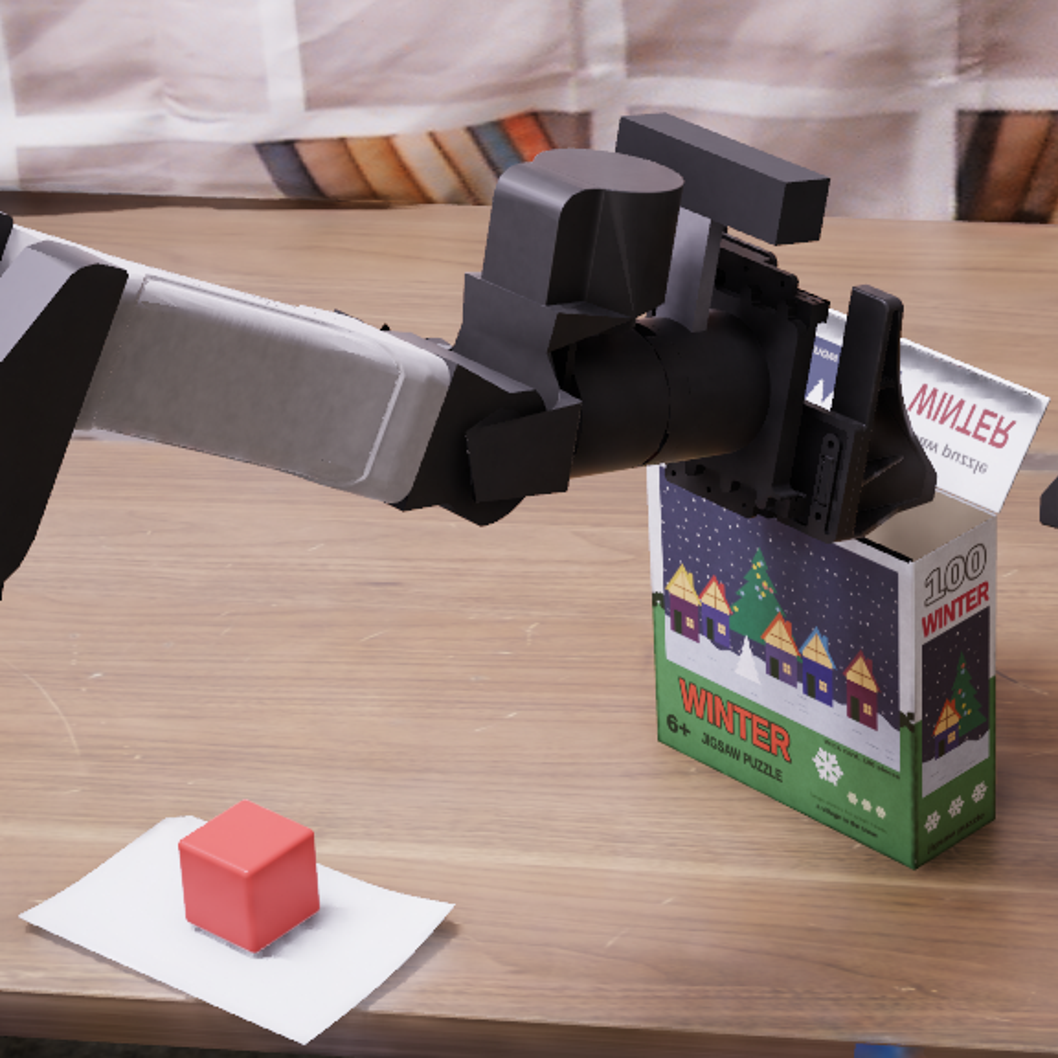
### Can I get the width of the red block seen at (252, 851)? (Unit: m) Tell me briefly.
The red block seen at (252, 851): about 0.06 metres.

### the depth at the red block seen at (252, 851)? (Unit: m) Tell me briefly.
1.86 metres.

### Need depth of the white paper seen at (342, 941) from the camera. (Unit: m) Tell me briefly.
Roughly 1.88 metres.

